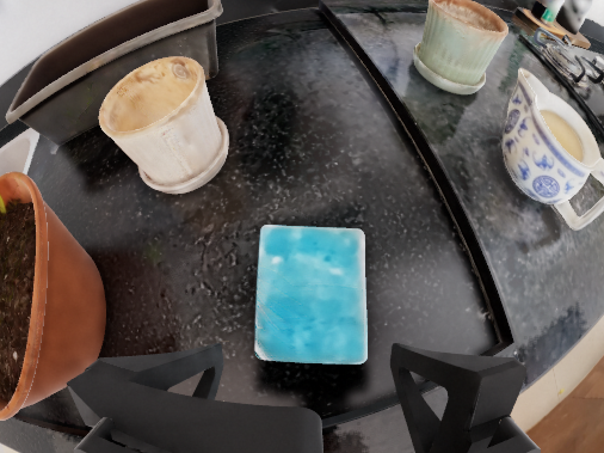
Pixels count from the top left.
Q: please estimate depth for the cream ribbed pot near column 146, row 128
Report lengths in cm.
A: roughly 16.6 centimeters
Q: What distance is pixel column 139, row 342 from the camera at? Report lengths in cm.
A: roughly 20.4 centimeters
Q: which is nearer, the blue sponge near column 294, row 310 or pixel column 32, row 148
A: the blue sponge near column 294, row 310
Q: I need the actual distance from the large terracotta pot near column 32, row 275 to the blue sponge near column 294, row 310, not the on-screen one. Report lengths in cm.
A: roughly 21.3 centimeters
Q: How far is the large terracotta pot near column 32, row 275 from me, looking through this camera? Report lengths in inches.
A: roughly 5.7 inches
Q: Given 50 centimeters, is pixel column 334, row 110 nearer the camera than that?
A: yes
